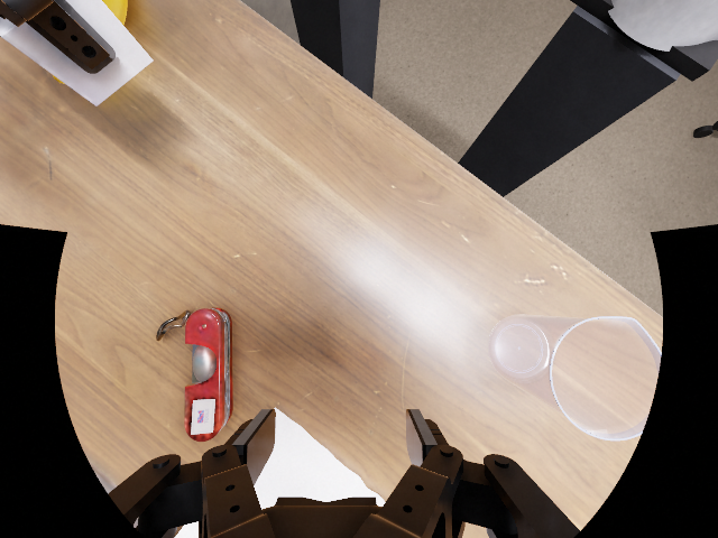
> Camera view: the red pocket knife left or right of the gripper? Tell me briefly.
Confirmed: left.
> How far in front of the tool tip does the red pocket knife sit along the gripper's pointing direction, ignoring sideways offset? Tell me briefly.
Something like 0.086 m.
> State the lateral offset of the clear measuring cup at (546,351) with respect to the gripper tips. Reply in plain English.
Roughly 0.138 m to the right for the clear measuring cup.
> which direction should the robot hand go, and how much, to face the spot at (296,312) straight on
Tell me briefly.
Approximately 0.053 m to the left and 0.054 m up.
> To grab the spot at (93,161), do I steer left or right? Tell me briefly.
Left!
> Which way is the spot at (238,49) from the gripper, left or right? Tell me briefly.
Left, judging by the image.
